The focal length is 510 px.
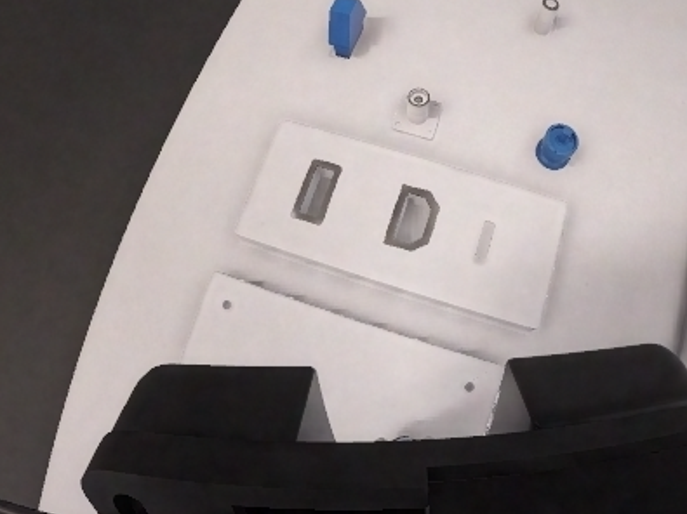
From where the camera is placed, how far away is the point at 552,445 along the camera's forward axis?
3.7 cm

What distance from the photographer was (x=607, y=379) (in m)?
0.044

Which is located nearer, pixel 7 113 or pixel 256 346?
pixel 256 346

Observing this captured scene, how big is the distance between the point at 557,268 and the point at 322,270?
0.291 ft

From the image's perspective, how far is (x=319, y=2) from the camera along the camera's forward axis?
218 millimetres

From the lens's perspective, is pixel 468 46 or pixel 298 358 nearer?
pixel 298 358

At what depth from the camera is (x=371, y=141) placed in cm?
19.9

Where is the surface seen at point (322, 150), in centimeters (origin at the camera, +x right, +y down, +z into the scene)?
(-0.8, -4.1, 19.1)

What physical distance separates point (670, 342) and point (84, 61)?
0.308 meters

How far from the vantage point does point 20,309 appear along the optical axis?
208mm

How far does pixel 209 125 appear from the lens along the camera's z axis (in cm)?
20.9

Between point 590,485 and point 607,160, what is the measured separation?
0.186 metres

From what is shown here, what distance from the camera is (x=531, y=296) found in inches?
6.73

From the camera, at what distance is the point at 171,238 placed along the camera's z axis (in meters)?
0.199

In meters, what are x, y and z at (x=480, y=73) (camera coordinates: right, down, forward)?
(0.058, -0.078, 0.201)

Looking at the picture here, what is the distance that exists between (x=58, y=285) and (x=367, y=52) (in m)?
0.174

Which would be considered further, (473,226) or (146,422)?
(473,226)

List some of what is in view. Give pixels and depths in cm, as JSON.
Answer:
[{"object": "blue block", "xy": [352, 7], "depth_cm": 18.5}]
